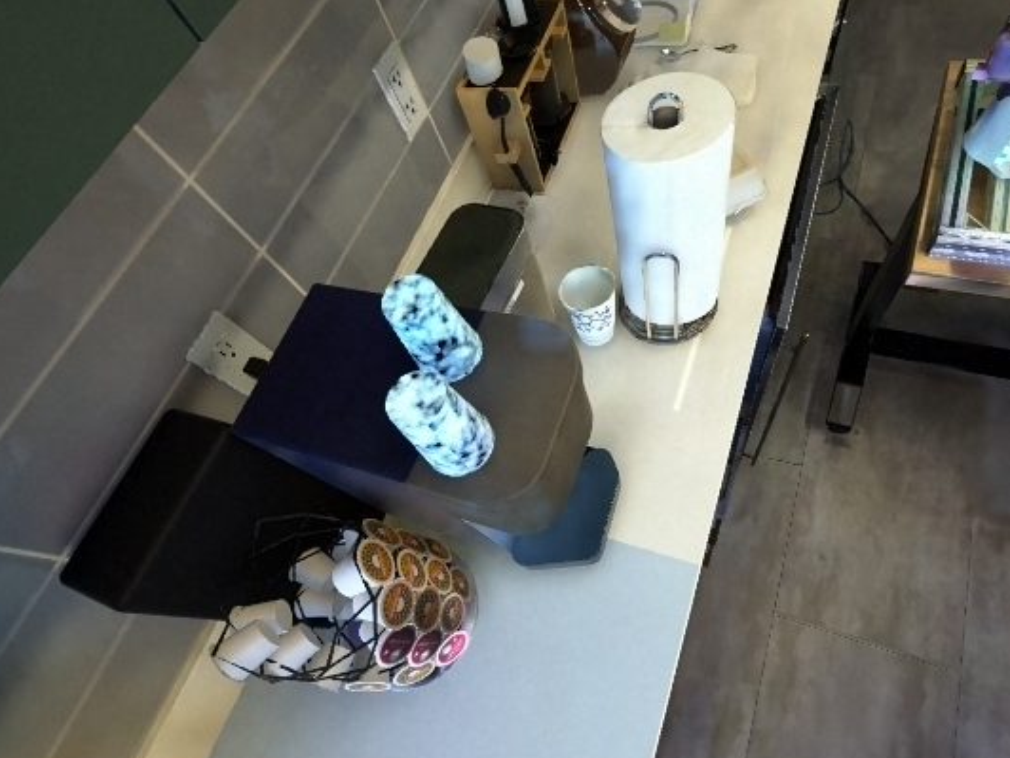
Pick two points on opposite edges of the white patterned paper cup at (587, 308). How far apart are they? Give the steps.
True size: about 12.1 cm
Opposite edges: (587, 265), (587, 343)
Apparent size = 343 - 265 = 78 px
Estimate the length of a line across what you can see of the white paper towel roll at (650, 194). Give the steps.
True size: about 14.3 cm
Opposite edges: (609, 191), (726, 202)
Apparent size = sqrt((726 - 609)^2 + (202 - 191)^2) = 118 px
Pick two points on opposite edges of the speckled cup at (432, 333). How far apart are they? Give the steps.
True size: about 9.8 cm
Opposite edges: (392, 284), (467, 374)
Apparent size = sqrt((467 - 392)^2 + (374 - 284)^2) = 117 px
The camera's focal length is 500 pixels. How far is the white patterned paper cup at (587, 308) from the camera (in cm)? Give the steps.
Distance = focal length * true size / apparent size = 500 * 12.1 / 78 = 77.6 cm
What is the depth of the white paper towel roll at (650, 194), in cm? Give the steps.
Distance = focal length * true size / apparent size = 500 * 14.3 / 118 = 60.6 cm
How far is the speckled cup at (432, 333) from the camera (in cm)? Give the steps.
Distance = focal length * true size / apparent size = 500 * 9.8 / 117 = 41.9 cm
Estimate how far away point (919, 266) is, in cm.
91.8
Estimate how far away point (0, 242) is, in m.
0.182
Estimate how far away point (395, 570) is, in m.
0.541
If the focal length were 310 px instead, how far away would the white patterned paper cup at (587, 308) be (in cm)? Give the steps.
Distance = focal length * true size / apparent size = 310 * 12.1 / 78 = 48.1 cm
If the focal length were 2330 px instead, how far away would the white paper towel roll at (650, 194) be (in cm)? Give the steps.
Distance = focal length * true size / apparent size = 2330 * 14.3 / 118 = 282.4 cm
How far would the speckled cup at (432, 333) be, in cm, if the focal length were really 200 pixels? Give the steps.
Distance = focal length * true size / apparent size = 200 * 9.8 / 117 = 16.8 cm
